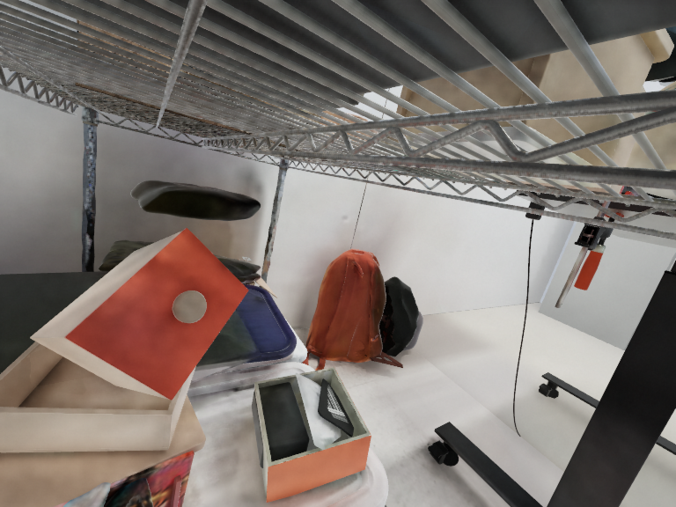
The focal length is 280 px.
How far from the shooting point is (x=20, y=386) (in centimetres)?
25.8

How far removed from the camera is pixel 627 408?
0.51 metres

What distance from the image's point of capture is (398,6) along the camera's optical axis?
8.0 cm

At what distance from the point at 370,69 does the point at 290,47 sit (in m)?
0.04

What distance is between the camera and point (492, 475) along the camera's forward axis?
2.271 ft

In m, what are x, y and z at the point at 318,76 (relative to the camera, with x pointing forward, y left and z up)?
(0.136, 0.010, 0.086)

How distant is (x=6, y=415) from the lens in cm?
21.7

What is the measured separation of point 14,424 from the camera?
22.2cm

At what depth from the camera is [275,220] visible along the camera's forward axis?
3.218 feet

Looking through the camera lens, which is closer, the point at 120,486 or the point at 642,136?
the point at 642,136

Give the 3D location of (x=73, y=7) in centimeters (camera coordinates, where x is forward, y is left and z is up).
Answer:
(13.9, 13.2, 12.3)

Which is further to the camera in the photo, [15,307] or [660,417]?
[660,417]

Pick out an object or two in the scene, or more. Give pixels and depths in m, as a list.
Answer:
- orange-red rucksack (346, 292): 1.054 m
- orange-red box lid (137, 336): 0.213 m
- blue tray (263, 331): 0.558 m

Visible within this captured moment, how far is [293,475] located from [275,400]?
0.10m

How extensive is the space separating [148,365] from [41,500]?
0.13 m

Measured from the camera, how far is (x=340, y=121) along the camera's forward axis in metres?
0.21

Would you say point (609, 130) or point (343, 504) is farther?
point (343, 504)

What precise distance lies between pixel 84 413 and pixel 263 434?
0.616ft
